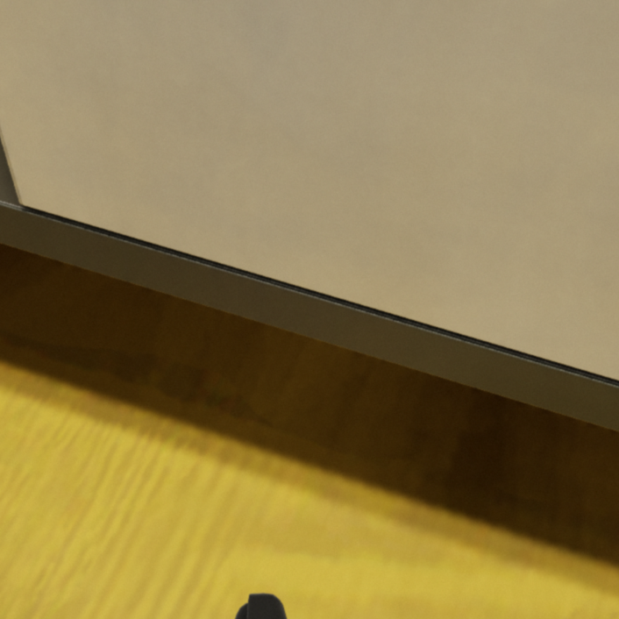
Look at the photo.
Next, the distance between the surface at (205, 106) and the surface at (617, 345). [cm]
9.7 cm

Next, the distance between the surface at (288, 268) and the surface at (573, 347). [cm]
6.5 cm

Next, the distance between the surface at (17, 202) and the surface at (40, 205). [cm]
1.0 cm

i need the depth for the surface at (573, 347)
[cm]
22.9 cm

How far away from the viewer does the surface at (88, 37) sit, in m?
0.211 m

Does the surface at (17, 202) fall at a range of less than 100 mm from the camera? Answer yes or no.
No

